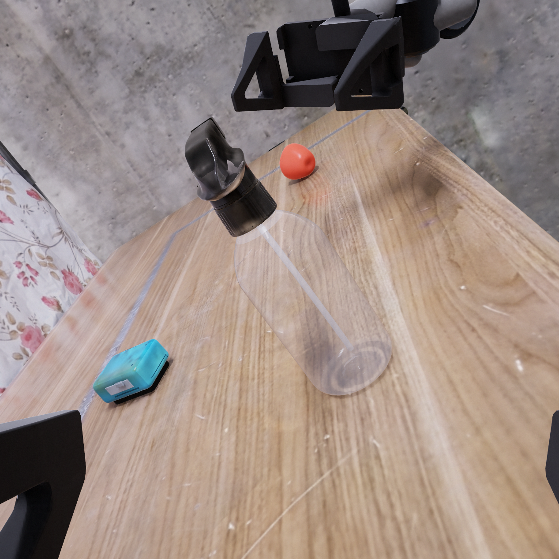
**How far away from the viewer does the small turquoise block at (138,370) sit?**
49.3 cm.

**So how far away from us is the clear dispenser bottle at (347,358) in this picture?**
31.2 cm.

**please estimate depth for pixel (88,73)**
116.3 cm.

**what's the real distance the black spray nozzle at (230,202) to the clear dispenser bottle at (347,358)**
11.4 cm.

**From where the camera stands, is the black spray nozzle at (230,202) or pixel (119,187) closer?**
The black spray nozzle at (230,202).

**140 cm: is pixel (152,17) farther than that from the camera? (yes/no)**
No.

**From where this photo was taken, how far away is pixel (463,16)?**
50.6 cm.

